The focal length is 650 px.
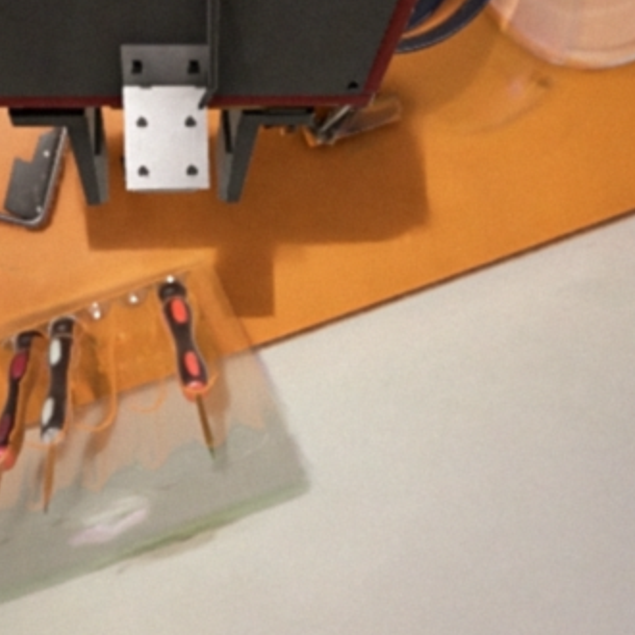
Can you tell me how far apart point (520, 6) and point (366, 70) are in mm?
193

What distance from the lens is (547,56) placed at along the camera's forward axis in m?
0.376

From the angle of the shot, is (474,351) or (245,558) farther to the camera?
(474,351)

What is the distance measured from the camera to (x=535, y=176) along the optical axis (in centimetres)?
38.7

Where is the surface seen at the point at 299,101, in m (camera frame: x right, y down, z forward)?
(-0.009, -0.077, 0.230)

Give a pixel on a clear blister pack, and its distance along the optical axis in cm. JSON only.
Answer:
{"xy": [176, 353], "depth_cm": 27.3}

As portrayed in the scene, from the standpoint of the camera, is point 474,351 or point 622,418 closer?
point 622,418

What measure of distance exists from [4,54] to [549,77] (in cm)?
29.8

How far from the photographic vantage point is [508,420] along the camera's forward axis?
0.651ft

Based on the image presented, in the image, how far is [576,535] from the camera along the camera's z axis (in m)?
0.141

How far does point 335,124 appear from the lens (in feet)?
1.131

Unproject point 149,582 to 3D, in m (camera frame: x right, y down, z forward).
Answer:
(-0.044, 0.067, 0.163)

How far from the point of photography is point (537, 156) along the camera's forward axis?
38.6 centimetres

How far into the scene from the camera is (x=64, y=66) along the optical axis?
0.195 meters

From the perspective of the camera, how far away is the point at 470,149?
37.5 cm

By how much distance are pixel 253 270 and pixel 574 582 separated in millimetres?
251

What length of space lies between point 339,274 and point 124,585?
0.757ft
